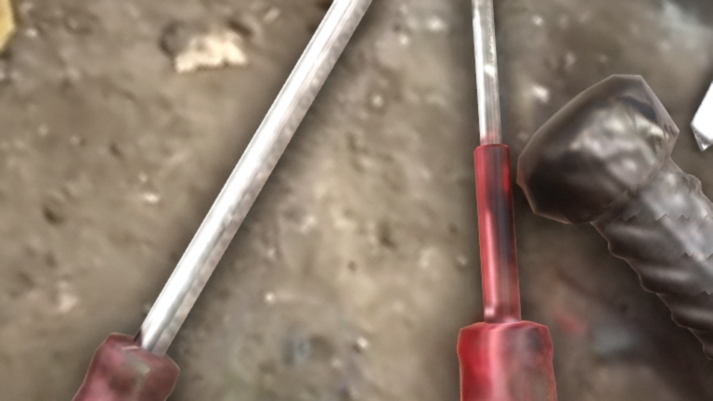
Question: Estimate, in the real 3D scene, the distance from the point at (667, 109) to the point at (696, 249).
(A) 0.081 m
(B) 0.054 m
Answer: (B) 0.054 m

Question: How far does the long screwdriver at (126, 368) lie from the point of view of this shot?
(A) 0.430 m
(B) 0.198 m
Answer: (B) 0.198 m

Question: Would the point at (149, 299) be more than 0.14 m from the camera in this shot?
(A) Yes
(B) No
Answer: (A) Yes

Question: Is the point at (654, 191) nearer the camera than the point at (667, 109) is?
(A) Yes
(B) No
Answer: (A) Yes

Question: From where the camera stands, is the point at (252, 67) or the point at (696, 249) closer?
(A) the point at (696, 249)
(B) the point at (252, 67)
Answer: (A) the point at (696, 249)

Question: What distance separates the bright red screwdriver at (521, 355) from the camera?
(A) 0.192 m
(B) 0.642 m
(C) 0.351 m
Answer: (A) 0.192 m

